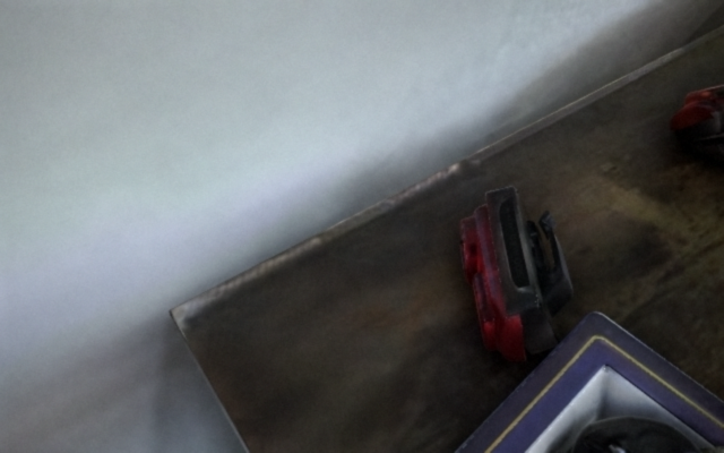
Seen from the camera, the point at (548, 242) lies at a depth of 34 centimetres.
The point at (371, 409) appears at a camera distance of 30 centimetres.
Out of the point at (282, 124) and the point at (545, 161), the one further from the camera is the point at (545, 161).
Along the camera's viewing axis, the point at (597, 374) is 28 centimetres out.
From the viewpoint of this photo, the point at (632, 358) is 28 centimetres away.
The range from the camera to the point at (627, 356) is 28 centimetres.
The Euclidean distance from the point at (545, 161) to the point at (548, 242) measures 5 centimetres.
